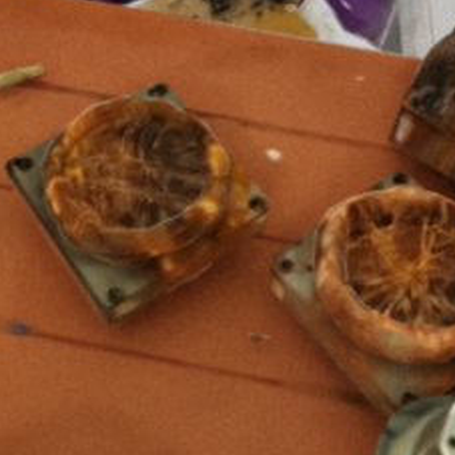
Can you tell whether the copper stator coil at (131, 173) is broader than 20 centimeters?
No
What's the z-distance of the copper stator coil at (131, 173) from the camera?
31.7 centimeters
